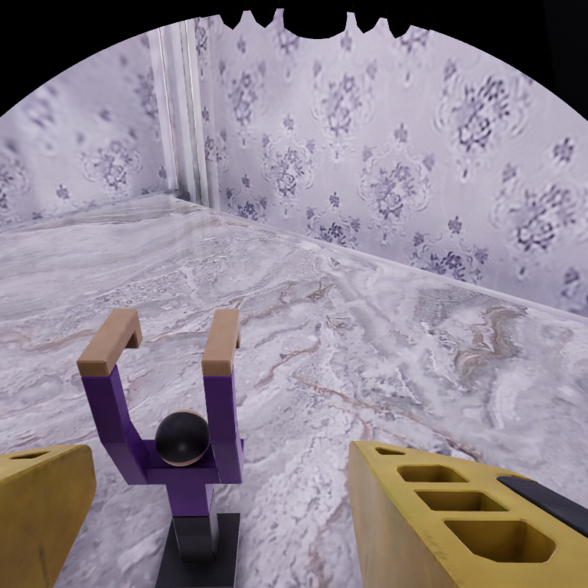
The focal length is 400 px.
The vertical component of the spot at pixel column 210, row 35's offset from the gripper axis, in the wrist image, is 8.5 inches up.
For the fingers to line up with the spot at pixel column 210, row 35, the hand should shift 2.6 inches to the left.
To line the gripper up with the spot at pixel column 581, row 193, it needs to move 8.3 inches to the right.
To aim the arm at the spot at pixel column 364, row 282, jog it 2.5 inches to the right and 0.3 inches up.
